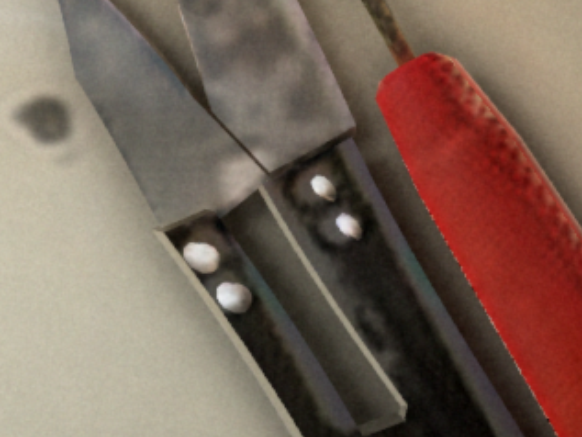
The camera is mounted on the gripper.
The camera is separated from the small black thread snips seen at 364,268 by 11.2 cm.
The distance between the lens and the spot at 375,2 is 11.2 cm.
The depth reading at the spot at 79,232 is 12.2 cm.
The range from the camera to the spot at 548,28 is 11.6 cm.
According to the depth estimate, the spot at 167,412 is 12.0 cm from the camera.
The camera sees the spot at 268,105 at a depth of 11.6 cm.
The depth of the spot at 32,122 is 12.3 cm.
